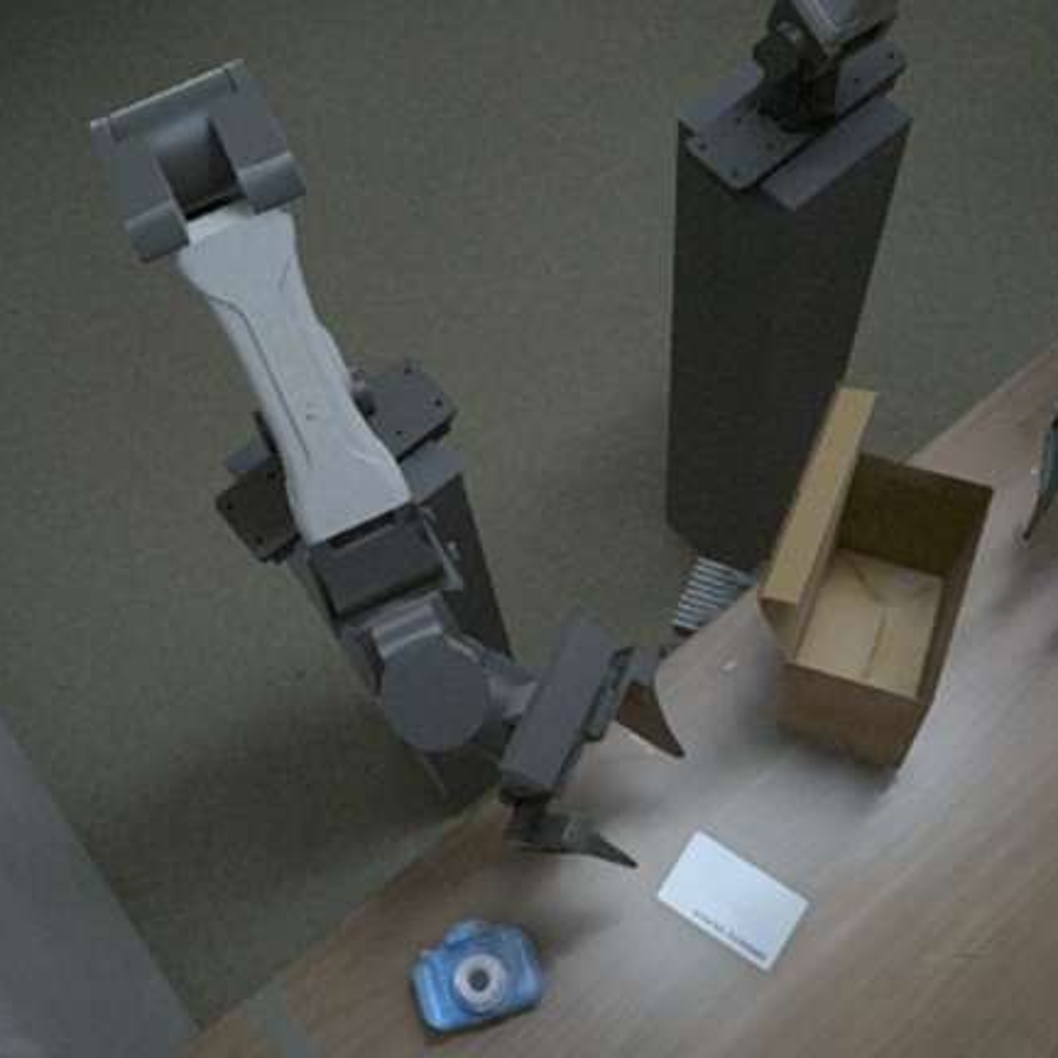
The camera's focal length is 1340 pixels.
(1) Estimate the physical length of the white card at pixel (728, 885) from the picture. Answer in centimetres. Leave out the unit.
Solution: 8.6
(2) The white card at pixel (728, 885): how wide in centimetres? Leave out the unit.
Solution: 5.5
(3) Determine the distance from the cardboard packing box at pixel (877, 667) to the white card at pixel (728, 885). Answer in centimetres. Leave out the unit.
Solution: 19.0
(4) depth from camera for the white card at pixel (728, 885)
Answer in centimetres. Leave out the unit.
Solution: 91.1
